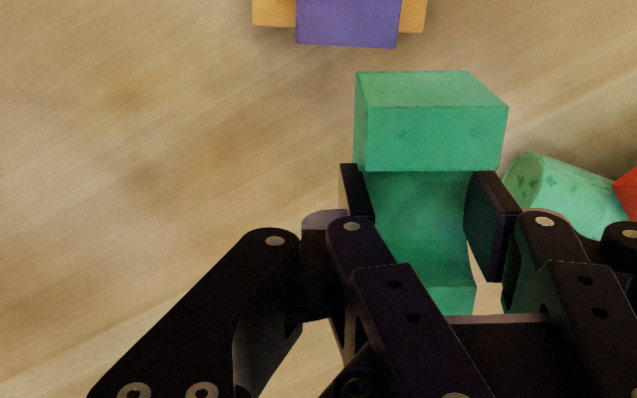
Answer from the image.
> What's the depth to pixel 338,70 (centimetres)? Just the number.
24.7
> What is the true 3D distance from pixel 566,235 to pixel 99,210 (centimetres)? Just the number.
24.1
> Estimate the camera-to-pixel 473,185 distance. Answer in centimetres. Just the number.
15.2
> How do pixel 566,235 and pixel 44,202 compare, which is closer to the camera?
pixel 566,235
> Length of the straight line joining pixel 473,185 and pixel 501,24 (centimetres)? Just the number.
12.4
